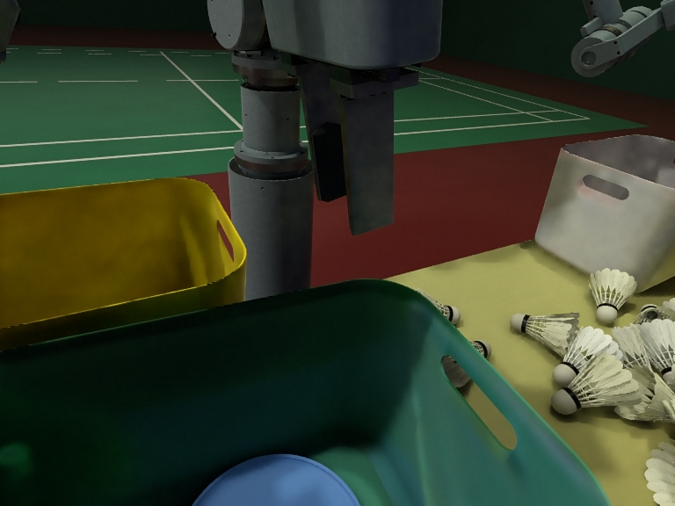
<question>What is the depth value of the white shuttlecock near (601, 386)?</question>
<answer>44.9 centimetres</answer>
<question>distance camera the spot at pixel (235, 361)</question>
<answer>31.7 centimetres</answer>
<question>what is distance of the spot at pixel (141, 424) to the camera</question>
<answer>31.0 centimetres</answer>
